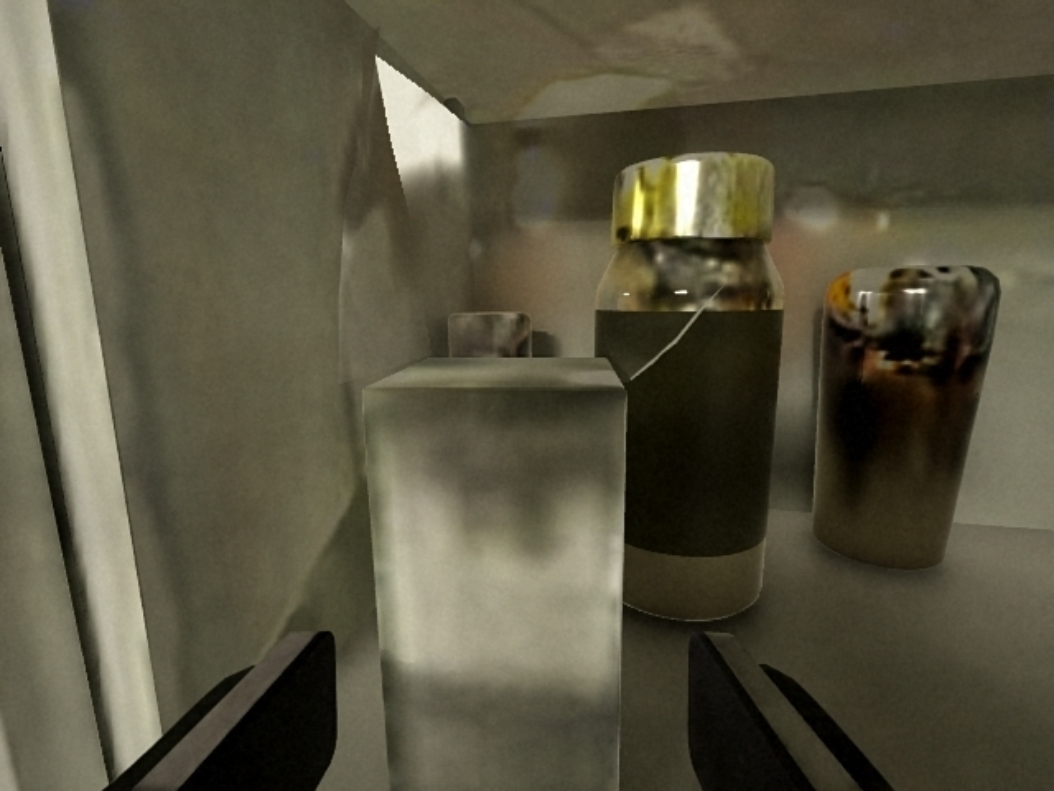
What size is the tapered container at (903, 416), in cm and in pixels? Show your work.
True span: about 14.1 cm
Edge pixels: (871, 565), (917, 265)
Span in the image = sqrt((917 - 871)^2 + (565 - 265)^2) = 304 px
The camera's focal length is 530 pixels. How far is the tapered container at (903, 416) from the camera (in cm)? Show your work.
Distance from the camera = focal length * true span / span in the image = 530 * 14.1 / 304 = 24.6 cm
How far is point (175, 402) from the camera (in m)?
0.127
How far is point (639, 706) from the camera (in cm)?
17.1
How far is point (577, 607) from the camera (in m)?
0.082
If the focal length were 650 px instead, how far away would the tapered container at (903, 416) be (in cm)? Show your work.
Distance from the camera = focal length * true span / span in the image = 650 * 14.1 / 304 = 30.1 cm
